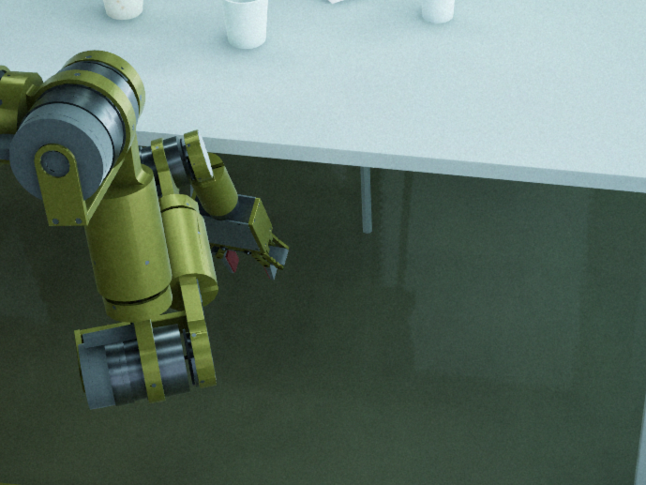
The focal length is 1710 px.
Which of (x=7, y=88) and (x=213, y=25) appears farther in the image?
(x=213, y=25)

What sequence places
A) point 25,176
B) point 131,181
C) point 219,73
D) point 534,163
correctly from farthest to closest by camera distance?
point 219,73 → point 534,163 → point 131,181 → point 25,176

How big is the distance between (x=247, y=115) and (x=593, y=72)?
48.3 centimetres

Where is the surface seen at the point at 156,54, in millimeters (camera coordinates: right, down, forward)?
(-237, -266, 2427)

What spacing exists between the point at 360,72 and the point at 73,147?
0.837 meters

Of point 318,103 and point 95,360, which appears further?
point 318,103

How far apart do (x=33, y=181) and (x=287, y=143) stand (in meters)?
0.664

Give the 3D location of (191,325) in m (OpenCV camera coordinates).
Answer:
(-0.146, 0.091, 1.896)

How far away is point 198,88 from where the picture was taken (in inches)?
92.82

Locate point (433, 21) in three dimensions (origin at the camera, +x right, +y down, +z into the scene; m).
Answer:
(0.160, -0.320, 2.473)

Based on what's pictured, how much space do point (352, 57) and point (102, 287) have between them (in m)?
0.720

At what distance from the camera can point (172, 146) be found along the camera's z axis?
207.3 centimetres

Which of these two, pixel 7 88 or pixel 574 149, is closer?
pixel 7 88

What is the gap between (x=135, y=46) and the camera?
8.023 ft

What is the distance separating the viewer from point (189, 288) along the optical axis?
6.369ft

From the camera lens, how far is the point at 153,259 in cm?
180.2

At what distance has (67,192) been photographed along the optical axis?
5.342ft

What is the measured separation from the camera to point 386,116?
7.527ft

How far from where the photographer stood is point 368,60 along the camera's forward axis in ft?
7.881

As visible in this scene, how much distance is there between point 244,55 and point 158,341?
0.664 metres

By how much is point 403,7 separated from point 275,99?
11.73 inches

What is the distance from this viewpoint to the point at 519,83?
2.349 meters

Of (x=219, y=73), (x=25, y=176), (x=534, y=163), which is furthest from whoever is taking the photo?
(x=219, y=73)
